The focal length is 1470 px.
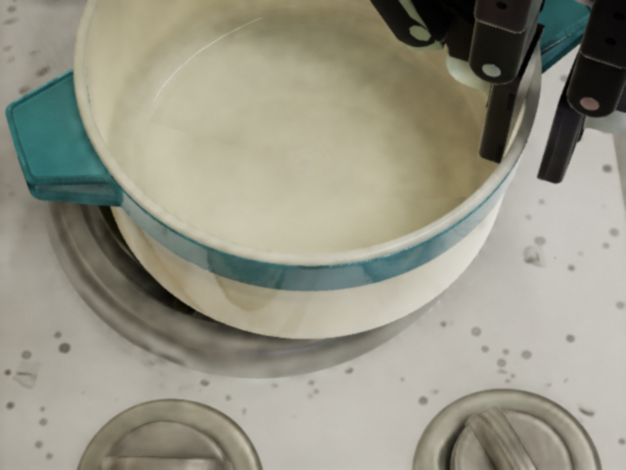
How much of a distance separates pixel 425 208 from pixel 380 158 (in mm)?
21

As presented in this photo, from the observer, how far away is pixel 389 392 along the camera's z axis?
1.405 ft

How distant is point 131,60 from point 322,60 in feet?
0.197

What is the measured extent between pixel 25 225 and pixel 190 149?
0.057m

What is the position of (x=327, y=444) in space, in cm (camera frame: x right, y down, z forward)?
(0.4, 6.0, 42.0)

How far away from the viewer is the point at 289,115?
0.446m

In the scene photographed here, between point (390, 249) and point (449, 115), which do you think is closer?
point (390, 249)

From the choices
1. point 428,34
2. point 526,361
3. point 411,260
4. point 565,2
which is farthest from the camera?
point 526,361

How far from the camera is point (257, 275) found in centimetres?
36.9

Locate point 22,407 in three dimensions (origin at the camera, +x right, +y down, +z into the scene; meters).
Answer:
(-0.084, 0.050, 0.424)

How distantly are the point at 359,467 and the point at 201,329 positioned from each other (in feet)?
0.197

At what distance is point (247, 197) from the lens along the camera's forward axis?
0.433 m

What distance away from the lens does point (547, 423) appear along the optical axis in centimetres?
41.3

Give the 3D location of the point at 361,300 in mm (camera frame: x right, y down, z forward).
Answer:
(13, 17, 388)

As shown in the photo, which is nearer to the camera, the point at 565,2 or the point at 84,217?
the point at 565,2

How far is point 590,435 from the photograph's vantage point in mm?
423

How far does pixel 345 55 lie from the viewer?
45.7 centimetres

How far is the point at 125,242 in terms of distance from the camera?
42.9 centimetres

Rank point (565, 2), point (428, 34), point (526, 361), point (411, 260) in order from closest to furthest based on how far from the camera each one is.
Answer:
point (428, 34) → point (411, 260) → point (565, 2) → point (526, 361)

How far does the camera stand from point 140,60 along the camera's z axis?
44.3 cm

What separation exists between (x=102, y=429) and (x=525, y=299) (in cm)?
13.2

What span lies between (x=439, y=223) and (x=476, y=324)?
0.081 meters

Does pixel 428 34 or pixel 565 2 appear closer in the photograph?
pixel 428 34
